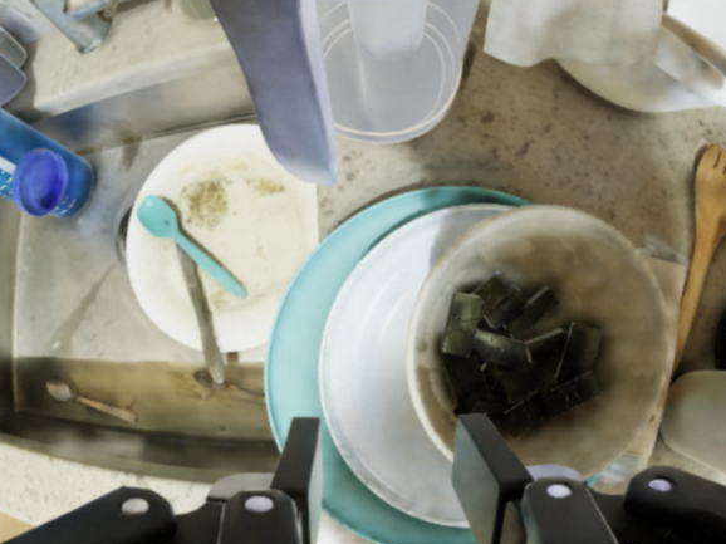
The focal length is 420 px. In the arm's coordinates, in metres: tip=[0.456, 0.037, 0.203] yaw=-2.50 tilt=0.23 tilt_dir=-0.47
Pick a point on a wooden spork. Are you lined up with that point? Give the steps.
Wooden spork: at (715, 216)
Spot straight below the gripper: (394, 379)
Offset right in the image ~ 0.293 m
Offset up in the image ~ 0.117 m
Image right, in the arm's axes = (cos(yaw), sin(yaw)) = (cos(-2.50), sin(-2.50)) = (-0.801, -0.598)
Image up, in the arm's axes = (-sin(yaw), cos(yaw)) = (0.598, -0.801)
Move = offset right * image right + offset up * image up = 0.293 * (-0.801, -0.598) + 0.117 * (0.598, -0.801) = (-0.165, -0.269) m
New position = tip + move = (0.456, 0.037) + (-0.165, -0.269) = (0.291, -0.232) m
Distance to move = sqrt((-0.165)**2 + (-0.269)**2) = 0.316 m
Lined up (within 0.02 m)? 0.316 >= 0.02, so no
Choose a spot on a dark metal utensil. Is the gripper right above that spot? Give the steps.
Dark metal utensil: at (214, 363)
Spot straight below the gripper: (394, 379)
Offset right in the image ~ -0.194 m
Offset up in the image ~ -0.002 m
Image right, in the arm's axes = (cos(yaw), sin(yaw)) = (cos(-2.50), sin(-2.50)) = (-0.801, -0.598)
Image up, in the arm's axes = (-sin(yaw), cos(yaw)) = (0.598, -0.801)
Move = offset right * image right + offset up * image up = -0.194 * (-0.801, -0.598) + (-0.002) * (0.598, -0.801) = (0.154, 0.118) m
New position = tip + move = (0.456, 0.037) + (0.154, 0.118) = (0.610, 0.155) m
Distance to move = sqrt(0.154**2 + 0.118**2) = 0.194 m
Lined up (within 0.02 m)? 0.194 >= 0.02, so no
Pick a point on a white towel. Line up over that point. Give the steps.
White towel: at (592, 4)
Spot straight below the gripper: (394, 379)
Offset right in the image ~ 0.104 m
Offset up in the image ~ 0.179 m
Image right, in the arm's axes = (cos(yaw), sin(yaw)) = (cos(-2.50), sin(-2.50)) = (-0.801, -0.598)
Image up, in the arm's axes = (-sin(yaw), cos(yaw)) = (0.598, -0.801)
Move = offset right * image right + offset up * image up = 0.104 * (-0.801, -0.598) + 0.179 * (0.598, -0.801) = (0.024, -0.206) m
New position = tip + move = (0.456, 0.037) + (0.024, -0.206) = (0.480, -0.169) m
Distance to move = sqrt(0.024**2 + (-0.206)**2) = 0.207 m
Lined up to begin with (within 0.02 m)? 0.207 >= 0.02, so no
